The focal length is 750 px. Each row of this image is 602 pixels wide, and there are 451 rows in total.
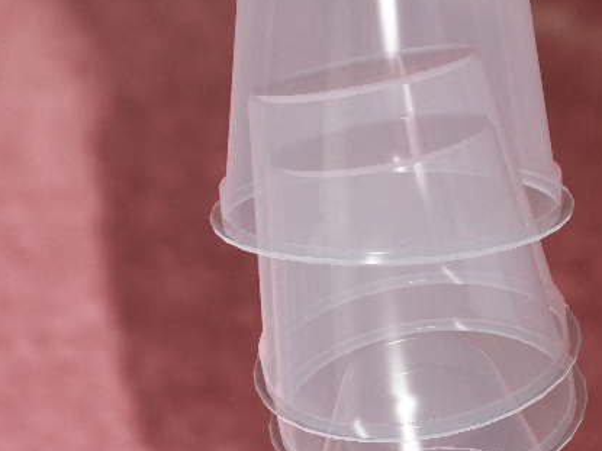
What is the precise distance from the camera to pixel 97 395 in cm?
13.2

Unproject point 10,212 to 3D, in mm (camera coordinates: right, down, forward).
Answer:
(-44, -2, 116)

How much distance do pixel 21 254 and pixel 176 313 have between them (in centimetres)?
2.6

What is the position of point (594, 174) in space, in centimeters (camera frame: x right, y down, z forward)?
(4.1, -0.7, 10.5)

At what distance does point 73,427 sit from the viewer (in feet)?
0.446

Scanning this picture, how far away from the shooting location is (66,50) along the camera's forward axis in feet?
0.337

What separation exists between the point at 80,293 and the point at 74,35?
4.2 cm

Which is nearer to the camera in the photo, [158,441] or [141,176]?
[141,176]

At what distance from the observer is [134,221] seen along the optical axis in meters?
0.115

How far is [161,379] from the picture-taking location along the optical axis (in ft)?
0.424

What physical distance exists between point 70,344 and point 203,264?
0.029 m

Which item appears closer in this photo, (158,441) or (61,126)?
(61,126)

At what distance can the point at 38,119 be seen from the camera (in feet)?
0.354

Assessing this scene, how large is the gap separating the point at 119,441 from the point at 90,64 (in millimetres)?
70

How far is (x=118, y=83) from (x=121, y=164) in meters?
0.012

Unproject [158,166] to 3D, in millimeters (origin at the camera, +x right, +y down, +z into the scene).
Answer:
(-21, -9, 110)

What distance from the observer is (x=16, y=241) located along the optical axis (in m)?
0.118

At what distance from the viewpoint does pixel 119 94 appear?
10.5cm

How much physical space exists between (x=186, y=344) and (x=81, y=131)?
0.039m

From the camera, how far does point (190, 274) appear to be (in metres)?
0.118
